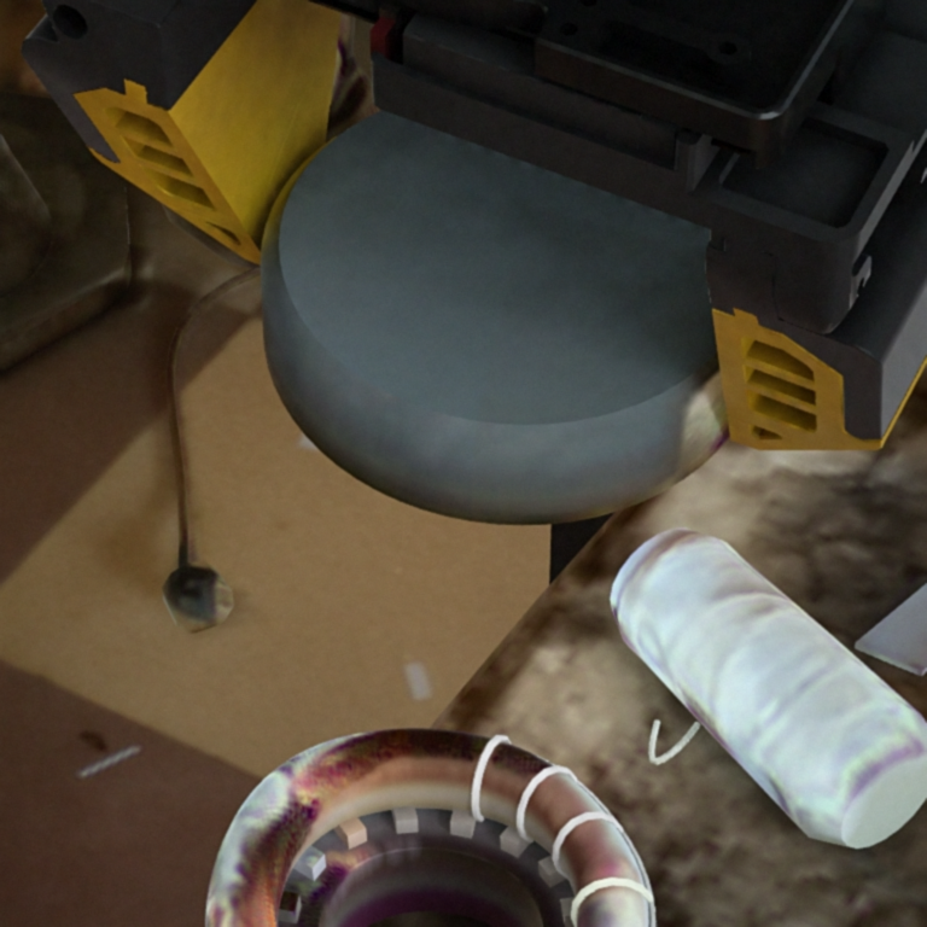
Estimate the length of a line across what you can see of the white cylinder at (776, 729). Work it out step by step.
Real size: about 8.0 cm
Endpoints: (613, 586), (893, 832)
Size in pixels = sqrt((893 - 613)^2 + (832 - 586)^2) = 373 px
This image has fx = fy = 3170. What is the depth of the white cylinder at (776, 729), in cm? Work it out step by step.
Depth = focal length * real size / size in pixels = 3170 * 8.0 / 373 = 68.0 cm
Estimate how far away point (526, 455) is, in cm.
47.4
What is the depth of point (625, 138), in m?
0.418
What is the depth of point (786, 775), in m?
0.641
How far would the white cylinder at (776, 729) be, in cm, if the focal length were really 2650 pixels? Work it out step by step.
Depth = focal length * real size / size in pixels = 2650 * 8.0 / 373 = 56.8 cm
